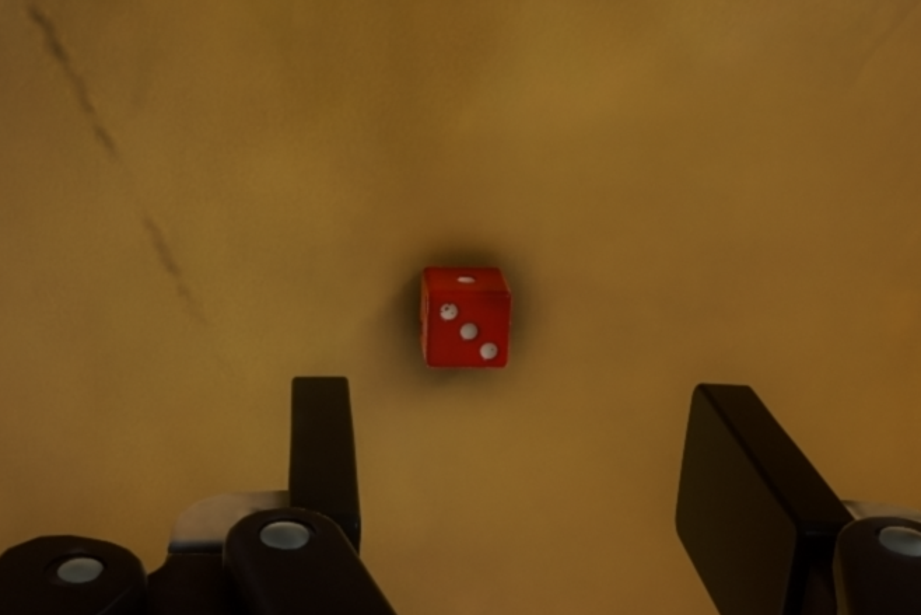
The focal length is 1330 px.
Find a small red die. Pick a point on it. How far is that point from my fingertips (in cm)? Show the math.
Where the fingertips would meet: at (511, 446), depth ≈ 17.2 cm
Small red die: at (468, 303), depth ≈ 22.7 cm
Forward = object depth − fingertip depth = 22.7 − 17.2 = 5.5 cm
Right of the fingertips ≈ 0.0 cm
Down from the fingertips ≈ -1.8 cm
Total distance = √(forward² + right² + down²) = √(5.5² + 0.0² + (-1.8)²) = 5.8 cm
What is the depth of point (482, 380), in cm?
24.9
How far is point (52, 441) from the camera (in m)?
0.25
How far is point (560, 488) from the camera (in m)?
0.26
